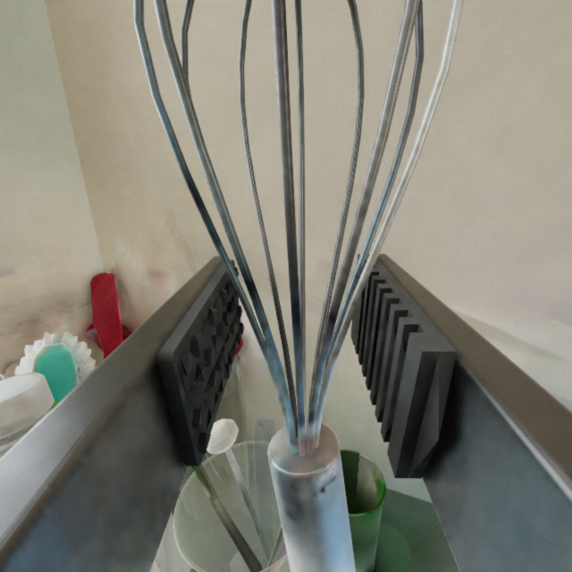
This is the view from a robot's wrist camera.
How far left or right of the fingertips is the white scoop at (230, 430)?
A) left 5 cm B) right 5 cm
=> A
What's the approach-axis offset to the white scoop at (230, 430) from the fingertips?
A) 21 cm B) 10 cm C) 15 cm D) 7 cm
=> D
What is the vertical displacement of the white scoop at (230, 430) from the gripper axis in the gripper's frame?
A) up 15 cm B) down 15 cm
=> B
